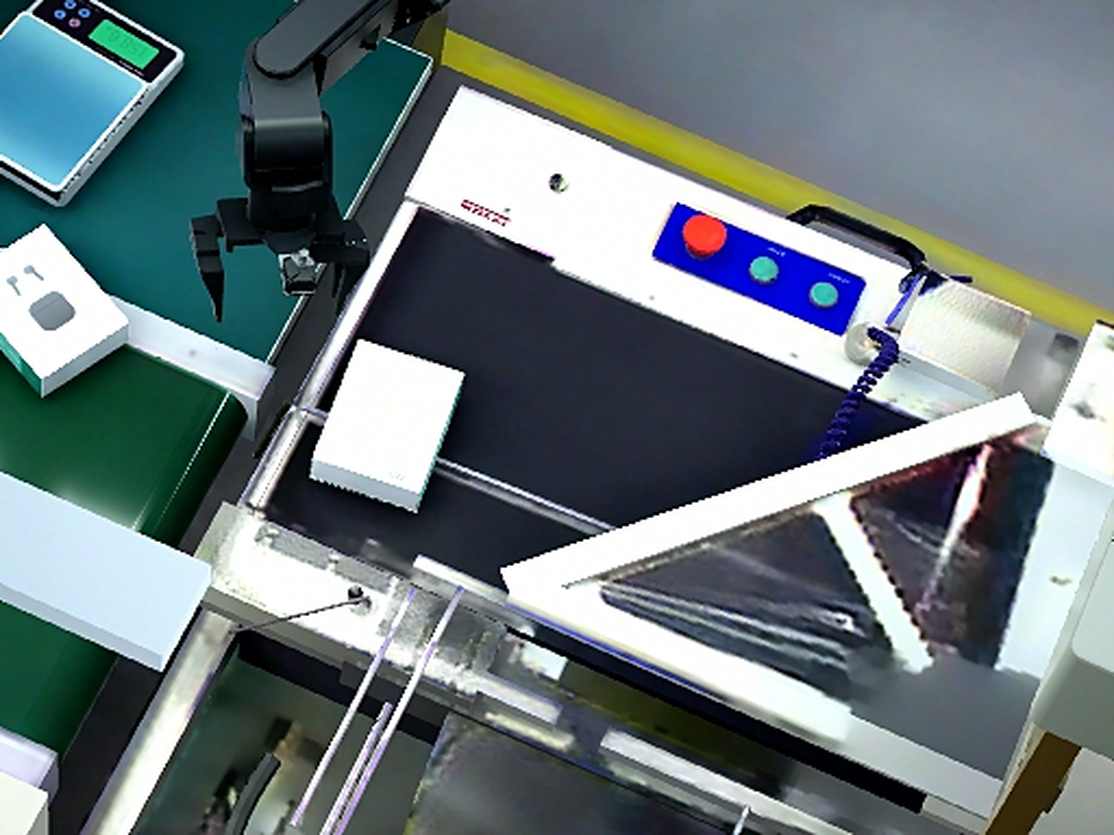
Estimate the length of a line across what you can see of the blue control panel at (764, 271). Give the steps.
Actual size: about 19.0 cm
Opposite edges: (663, 228), (854, 309)
Size in the image = sqrt((854 - 663)^2 + (309 - 228)^2) = 207 px
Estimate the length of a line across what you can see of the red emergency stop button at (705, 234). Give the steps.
Actual size: about 3.9 cm
Opposite edges: (683, 234), (726, 234)
Size in the image = 726 - 683 = 43 px
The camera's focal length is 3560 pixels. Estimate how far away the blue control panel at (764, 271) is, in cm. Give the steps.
Distance = focal length * actual size / size in the image = 3560 * 19.0 / 207 = 326.8 cm
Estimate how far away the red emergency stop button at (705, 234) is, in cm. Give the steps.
Distance = focal length * actual size / size in the image = 3560 * 3.9 / 43 = 322.9 cm
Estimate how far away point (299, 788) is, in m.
3.191
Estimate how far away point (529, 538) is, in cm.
310.5
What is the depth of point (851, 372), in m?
3.221
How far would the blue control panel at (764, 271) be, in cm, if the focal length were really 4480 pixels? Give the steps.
Distance = focal length * actual size / size in the image = 4480 * 19.0 / 207 = 411.2 cm
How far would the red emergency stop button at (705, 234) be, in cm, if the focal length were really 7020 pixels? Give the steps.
Distance = focal length * actual size / size in the image = 7020 * 3.9 / 43 = 636.7 cm
